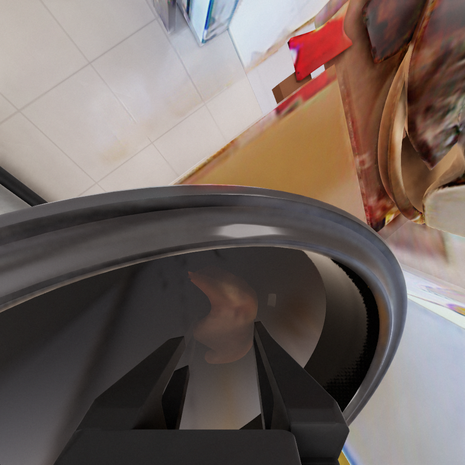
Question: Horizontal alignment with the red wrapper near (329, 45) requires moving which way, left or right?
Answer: right

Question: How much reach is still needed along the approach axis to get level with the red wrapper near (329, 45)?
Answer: 119 mm

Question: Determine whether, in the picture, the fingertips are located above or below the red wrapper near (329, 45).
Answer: below

